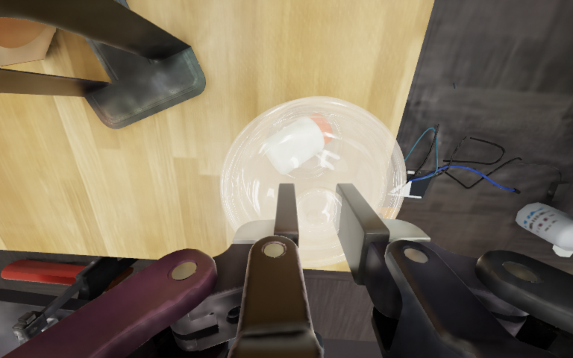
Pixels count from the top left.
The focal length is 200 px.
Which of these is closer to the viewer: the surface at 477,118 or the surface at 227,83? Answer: the surface at 227,83
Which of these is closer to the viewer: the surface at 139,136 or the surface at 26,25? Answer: the surface at 26,25
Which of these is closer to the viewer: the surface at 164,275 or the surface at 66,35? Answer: the surface at 164,275
